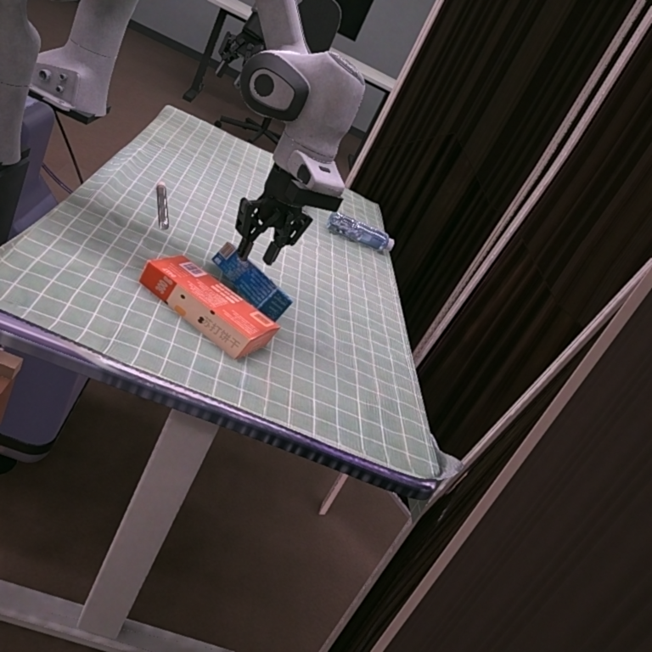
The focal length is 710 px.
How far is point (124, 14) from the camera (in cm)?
160.6
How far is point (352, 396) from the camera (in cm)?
114.4
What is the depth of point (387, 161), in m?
2.229
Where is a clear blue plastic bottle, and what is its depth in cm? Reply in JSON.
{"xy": [379, 243], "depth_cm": 181.5}
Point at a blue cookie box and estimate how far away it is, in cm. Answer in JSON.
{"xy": [231, 266], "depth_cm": 124.9}
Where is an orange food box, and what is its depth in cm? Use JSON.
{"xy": [171, 272], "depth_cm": 113.0}
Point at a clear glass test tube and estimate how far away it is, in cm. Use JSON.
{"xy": [165, 211], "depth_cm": 138.6}
